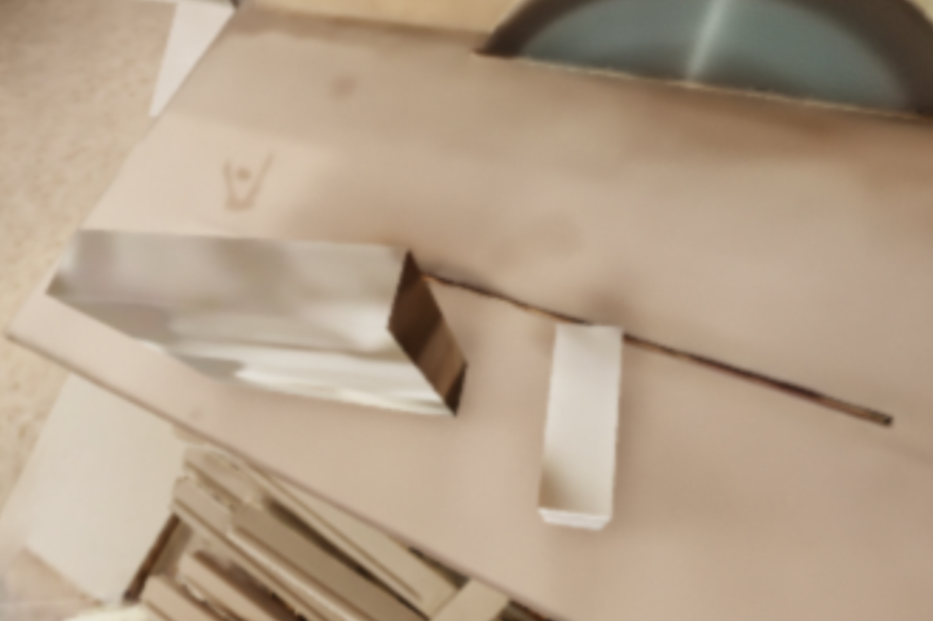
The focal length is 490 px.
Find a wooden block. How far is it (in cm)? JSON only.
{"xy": [262, 336], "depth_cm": 14.3}
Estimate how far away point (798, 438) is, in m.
0.165
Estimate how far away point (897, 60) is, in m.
0.185
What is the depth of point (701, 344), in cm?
18.2
